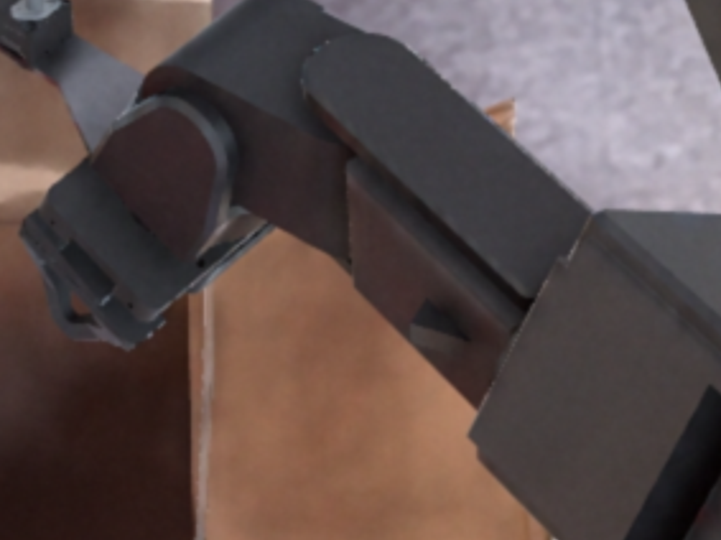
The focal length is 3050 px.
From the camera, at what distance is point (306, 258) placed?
1.396 meters

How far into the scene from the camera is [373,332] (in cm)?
133.6

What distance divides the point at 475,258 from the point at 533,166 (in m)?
0.044

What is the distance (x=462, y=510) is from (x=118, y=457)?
35.7 centimetres

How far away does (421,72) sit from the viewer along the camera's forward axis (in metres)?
1.084

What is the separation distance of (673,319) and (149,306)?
0.957 feet

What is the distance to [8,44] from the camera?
3.990 ft

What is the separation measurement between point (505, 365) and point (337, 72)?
14.3cm

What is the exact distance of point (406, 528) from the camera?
1.250 meters

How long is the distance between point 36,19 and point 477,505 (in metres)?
0.266

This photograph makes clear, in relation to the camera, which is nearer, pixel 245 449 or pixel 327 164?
pixel 327 164

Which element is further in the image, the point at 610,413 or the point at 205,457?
the point at 205,457

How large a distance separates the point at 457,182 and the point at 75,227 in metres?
0.203

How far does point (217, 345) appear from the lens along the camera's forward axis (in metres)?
1.391

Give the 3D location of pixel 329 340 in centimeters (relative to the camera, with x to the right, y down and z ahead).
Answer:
(-1.4, 3.1, 135.9)

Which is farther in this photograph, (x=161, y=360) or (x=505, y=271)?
(x=161, y=360)

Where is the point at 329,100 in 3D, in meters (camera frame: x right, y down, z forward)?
(-0.011, -0.060, 1.076)

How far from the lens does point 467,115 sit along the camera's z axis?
3.500 feet

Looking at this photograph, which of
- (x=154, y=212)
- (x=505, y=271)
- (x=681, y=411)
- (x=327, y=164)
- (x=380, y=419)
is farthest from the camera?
(x=380, y=419)

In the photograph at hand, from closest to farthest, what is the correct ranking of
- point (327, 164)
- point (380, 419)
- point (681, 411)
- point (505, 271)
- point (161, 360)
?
1. point (681, 411)
2. point (505, 271)
3. point (327, 164)
4. point (380, 419)
5. point (161, 360)

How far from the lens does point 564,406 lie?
38.74 inches

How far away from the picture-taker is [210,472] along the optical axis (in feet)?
4.384

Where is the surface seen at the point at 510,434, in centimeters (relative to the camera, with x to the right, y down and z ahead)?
(4.9, 5.4, 100.1)
